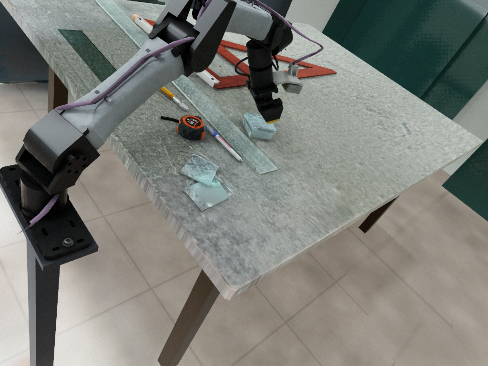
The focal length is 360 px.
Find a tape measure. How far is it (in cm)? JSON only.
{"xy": [192, 127], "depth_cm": 83.1}
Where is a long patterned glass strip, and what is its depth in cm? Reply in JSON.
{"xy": [264, 164], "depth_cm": 88.2}
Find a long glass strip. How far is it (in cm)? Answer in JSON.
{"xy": [86, 46], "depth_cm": 99.6}
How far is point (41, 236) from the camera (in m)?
0.520
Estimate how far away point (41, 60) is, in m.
2.017
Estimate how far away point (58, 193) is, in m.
0.526
